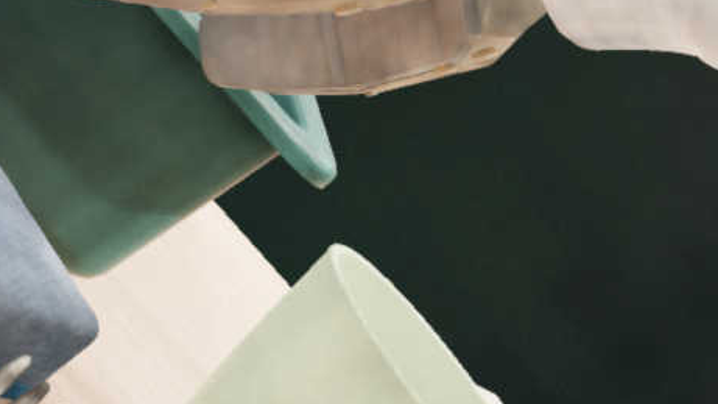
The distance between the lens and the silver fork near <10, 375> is 65.7 cm.
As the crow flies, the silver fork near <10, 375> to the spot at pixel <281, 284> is 40.7 cm.
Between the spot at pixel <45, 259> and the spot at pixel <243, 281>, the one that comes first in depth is the spot at pixel <45, 259>.
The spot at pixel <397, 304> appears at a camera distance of 74.7 cm.
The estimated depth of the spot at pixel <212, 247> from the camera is 100.5 cm.
